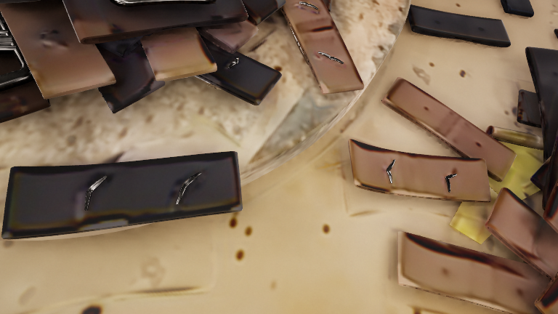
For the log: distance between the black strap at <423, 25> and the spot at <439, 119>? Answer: roughly 65 mm
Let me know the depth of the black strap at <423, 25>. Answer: roughly 199 mm
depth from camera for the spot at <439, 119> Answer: roughly 168 mm
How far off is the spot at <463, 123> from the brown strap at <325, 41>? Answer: roughly 78 mm
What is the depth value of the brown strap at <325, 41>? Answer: roughly 154 mm
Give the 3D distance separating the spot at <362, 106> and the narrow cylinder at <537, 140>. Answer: roughly 86 mm
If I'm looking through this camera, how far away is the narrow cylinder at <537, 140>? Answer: roughly 171 mm
